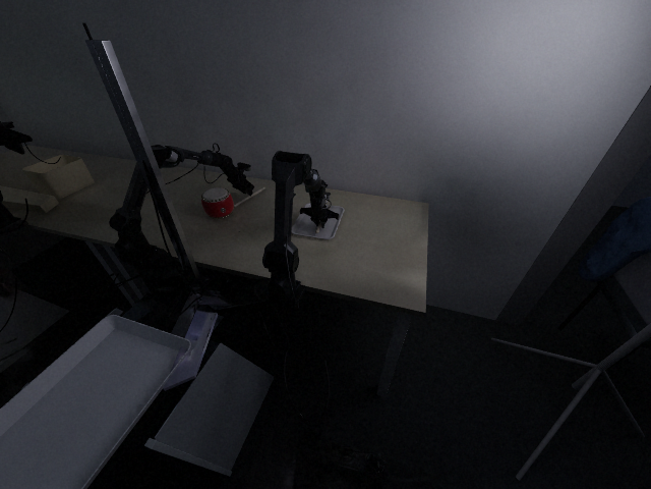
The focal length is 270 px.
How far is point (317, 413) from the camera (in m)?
1.322
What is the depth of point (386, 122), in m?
1.202
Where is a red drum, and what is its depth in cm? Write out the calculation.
Position in the image: (217, 197)
Edges: (212, 188), (222, 217)
Apparent span = sqrt((222 - 212)^2 + (217 - 188)^2) = 31 px
Actual span ≈ 14.3 cm
Depth = focal length * actual span / apparent span = 270 * 14.3 / 31 = 124.5 cm
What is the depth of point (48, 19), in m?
1.382
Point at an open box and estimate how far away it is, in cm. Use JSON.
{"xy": [71, 171], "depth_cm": 144.6}
